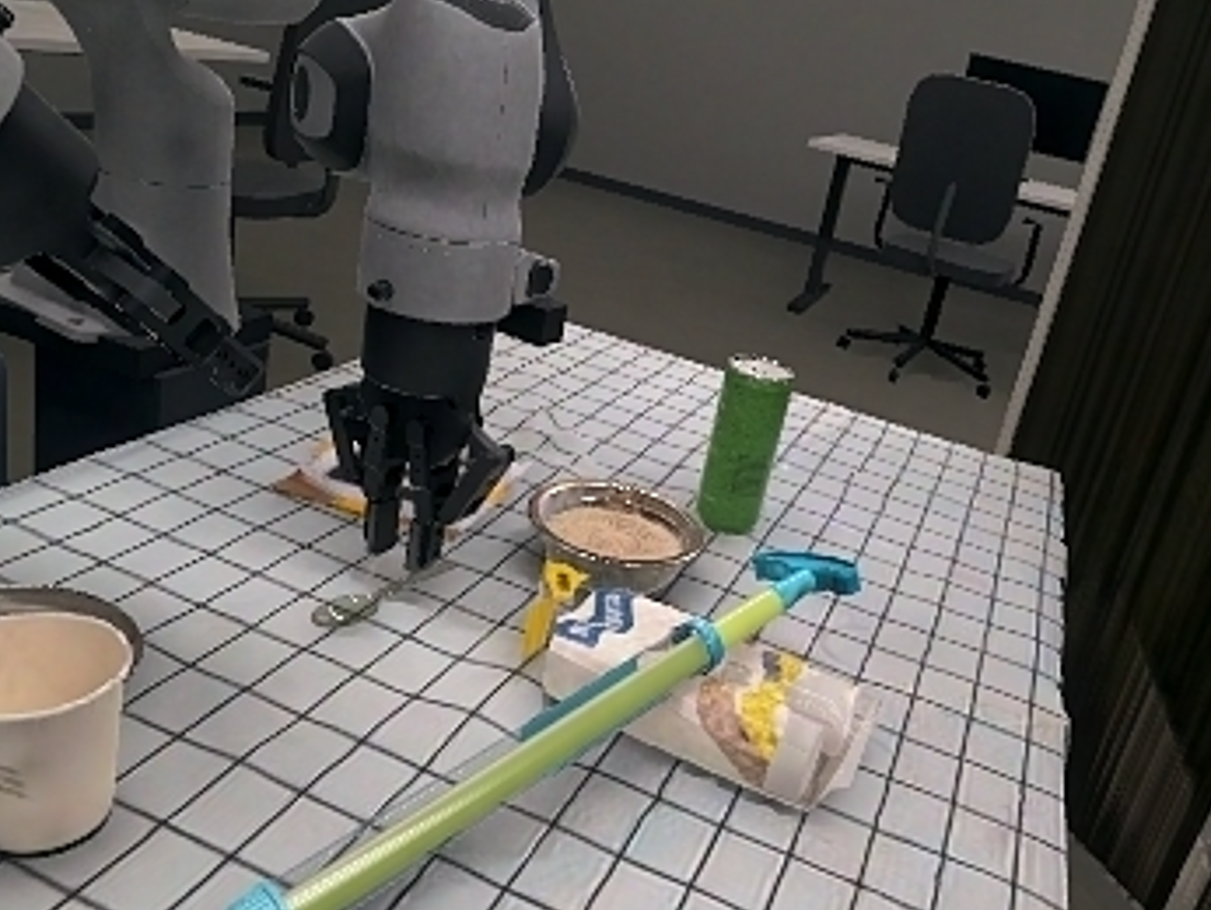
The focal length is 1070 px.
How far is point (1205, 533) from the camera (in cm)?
124.7
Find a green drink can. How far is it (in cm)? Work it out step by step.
Position in the image: (747, 407)
Edges: (721, 531), (764, 357)
Apparent size = √((764 - 721)² + (531 - 357)²) = 179 px
Physical size ≈ 14.6 cm
Distance = focal length · physical size / apparent size = 1070 · 14.6 / 179 = 87.3 cm
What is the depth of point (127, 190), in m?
0.919
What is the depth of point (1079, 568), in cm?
140.9
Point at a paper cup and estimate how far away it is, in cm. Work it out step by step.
Position in the image: (29, 789)
Edges: (3, 616), (90, 836)
Apparent size = √((90 - 3)² + (836 - 616)²) = 237 px
Physical size ≈ 10.3 cm
Distance = focal length · physical size / apparent size = 1070 · 10.3 / 237 = 46.5 cm
